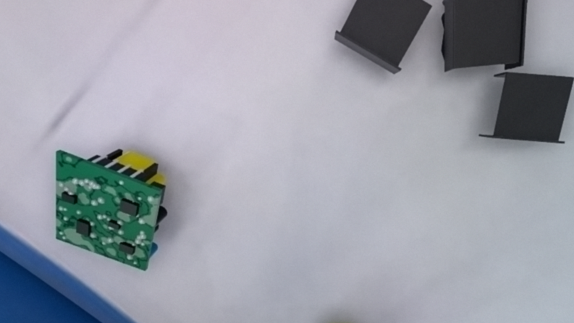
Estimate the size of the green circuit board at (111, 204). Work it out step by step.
Physical size ≈ 3.7 cm
Edge pixels: (111, 152), (111, 258)
Size in the image = 258 - 152 = 106 px
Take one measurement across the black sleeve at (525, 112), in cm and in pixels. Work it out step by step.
Physical size ≈ 2.0 cm
Edge pixels: (523, 140), (529, 73)
Size in the image = √((529 - 523)² + (140 - 73)²) = 67 px
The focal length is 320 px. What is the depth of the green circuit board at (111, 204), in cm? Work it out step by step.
Depth = focal length · physical size / size in the image = 320 · 3.7 / 106 = 11.2 cm
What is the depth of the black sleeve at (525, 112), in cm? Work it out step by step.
Depth = focal length · physical size / size in the image = 320 · 2.0 / 67 = 9.6 cm
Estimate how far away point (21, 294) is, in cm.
12.3
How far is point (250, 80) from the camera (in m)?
0.114
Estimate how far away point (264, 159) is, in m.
0.121
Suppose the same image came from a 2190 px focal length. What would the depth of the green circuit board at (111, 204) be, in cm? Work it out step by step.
Depth = focal length · physical size / size in the image = 2190 · 3.7 / 106 = 76.4 cm
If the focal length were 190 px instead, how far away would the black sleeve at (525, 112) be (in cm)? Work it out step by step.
Depth = focal length · physical size / size in the image = 190 · 2.0 / 67 = 5.7 cm
